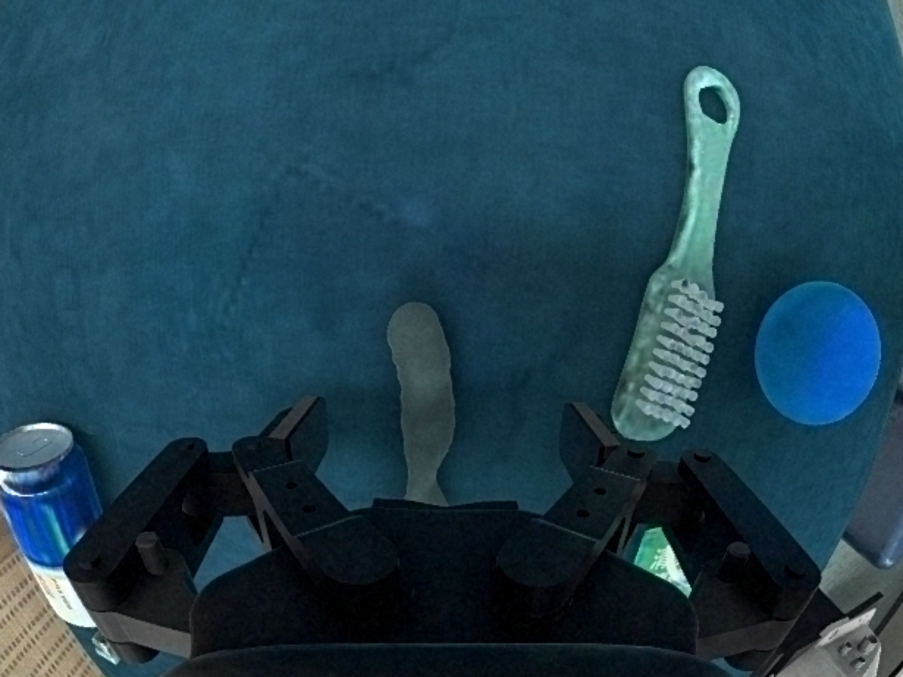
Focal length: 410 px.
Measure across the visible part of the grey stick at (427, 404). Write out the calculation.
Physical size ≈ 2.0 cm
Opposite edges: (402, 407), (455, 401)
Size in the image = √((455 − 402)² + (407 − 401)²) = 53 px
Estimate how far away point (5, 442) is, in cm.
12.2
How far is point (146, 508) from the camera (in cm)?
6.1
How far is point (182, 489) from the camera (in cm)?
7.4
